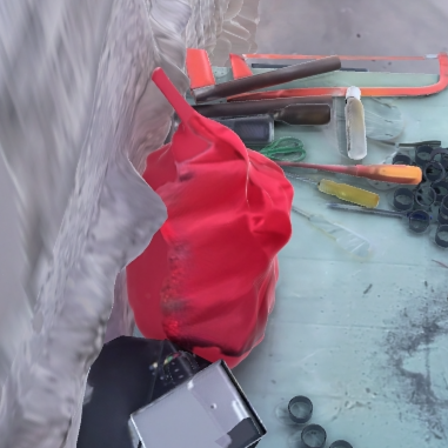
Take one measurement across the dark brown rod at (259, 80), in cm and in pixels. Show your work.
Real size: about 23.8 cm
Endpoints: (194, 97), (340, 61)
Size in pixels = sqrt((340 - 194)^2 + (97 - 61)^2) = 150 px
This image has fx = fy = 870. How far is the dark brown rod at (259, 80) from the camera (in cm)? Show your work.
Depth = focal length * real size / size in pixels = 870 * 23.8 / 150 = 138.0 cm
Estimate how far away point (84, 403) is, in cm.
92.5
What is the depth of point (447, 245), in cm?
119.6
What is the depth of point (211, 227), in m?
0.945
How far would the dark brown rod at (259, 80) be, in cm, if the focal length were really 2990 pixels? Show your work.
Depth = focal length * real size / size in pixels = 2990 * 23.8 / 150 = 474.4 cm
